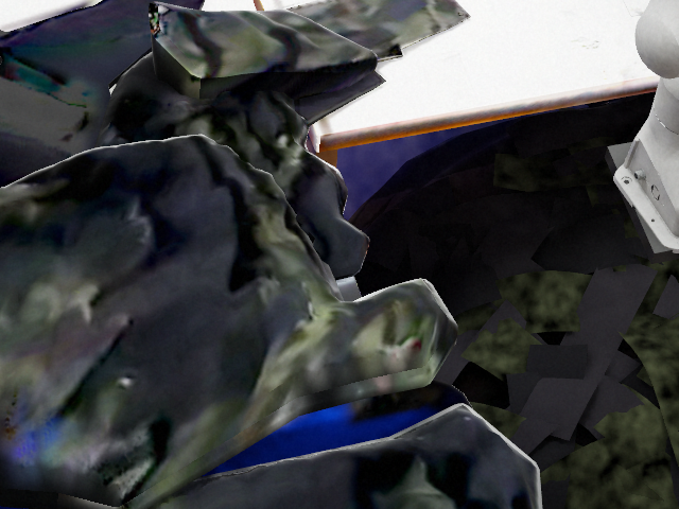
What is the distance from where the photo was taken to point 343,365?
2719 mm

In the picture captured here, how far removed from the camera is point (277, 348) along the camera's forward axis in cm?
271.1

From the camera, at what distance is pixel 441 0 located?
320.4 centimetres

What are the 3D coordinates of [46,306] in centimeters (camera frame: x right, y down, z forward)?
(-39.0, 7.0, 269.0)

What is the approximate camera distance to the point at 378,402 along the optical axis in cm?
289.2

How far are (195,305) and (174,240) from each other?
11.3 centimetres

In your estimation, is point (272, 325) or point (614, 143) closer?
point (272, 325)

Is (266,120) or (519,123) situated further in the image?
(519,123)

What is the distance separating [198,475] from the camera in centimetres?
267.2

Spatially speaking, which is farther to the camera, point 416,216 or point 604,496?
point 416,216

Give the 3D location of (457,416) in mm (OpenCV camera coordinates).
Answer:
(161, 220, 2757)

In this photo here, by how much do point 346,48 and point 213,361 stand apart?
0.619 metres

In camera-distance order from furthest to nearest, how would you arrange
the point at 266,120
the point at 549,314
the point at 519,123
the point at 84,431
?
1. the point at 519,123
2. the point at 549,314
3. the point at 266,120
4. the point at 84,431

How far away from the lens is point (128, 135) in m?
2.957

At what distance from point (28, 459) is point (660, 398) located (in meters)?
1.062

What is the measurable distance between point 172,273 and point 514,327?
768 mm

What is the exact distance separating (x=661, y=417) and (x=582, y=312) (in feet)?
0.788

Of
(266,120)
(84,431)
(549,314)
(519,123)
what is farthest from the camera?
(519,123)

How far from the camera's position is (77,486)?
102.63 inches

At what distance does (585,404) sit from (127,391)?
2.757 ft

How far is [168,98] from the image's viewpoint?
2.990m

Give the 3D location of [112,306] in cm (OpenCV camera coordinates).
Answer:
(-30.3, 7.0, 270.6)

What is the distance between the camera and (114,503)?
8.560 ft
